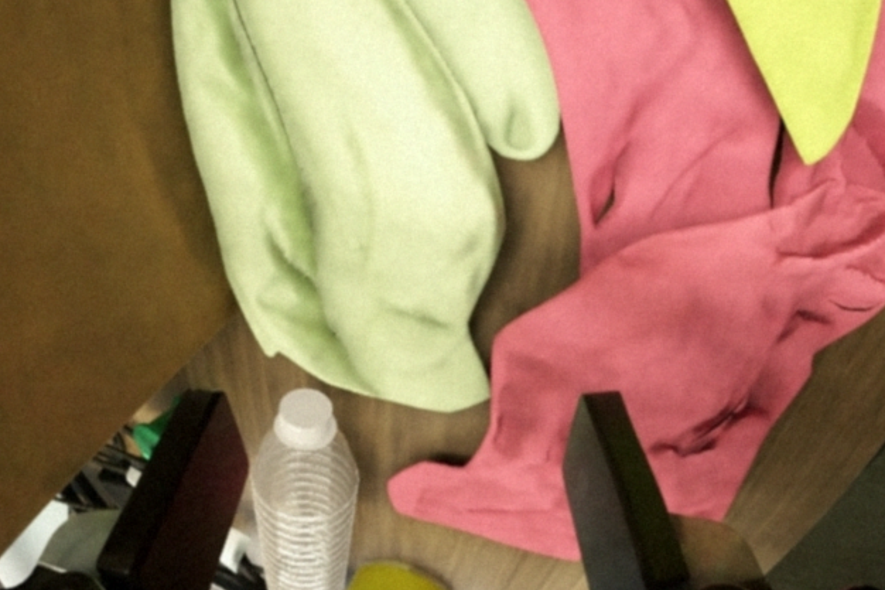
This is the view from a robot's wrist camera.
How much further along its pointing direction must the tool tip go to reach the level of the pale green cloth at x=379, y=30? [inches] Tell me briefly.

Approx. 4.1 inches.

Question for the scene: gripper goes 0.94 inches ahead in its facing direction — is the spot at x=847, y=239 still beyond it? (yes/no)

yes

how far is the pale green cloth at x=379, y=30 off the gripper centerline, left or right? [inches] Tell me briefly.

Around 0.4 inches left.

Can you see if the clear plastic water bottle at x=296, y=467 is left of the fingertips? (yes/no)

yes

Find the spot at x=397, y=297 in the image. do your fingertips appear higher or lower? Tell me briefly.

The fingertips are lower in the image.

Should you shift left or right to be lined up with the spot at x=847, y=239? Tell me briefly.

Right!

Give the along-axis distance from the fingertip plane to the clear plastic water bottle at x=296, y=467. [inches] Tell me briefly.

Looks like 3.9 inches.

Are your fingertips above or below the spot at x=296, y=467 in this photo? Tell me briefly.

The fingertips appear above the spot at x=296, y=467 in the photo.

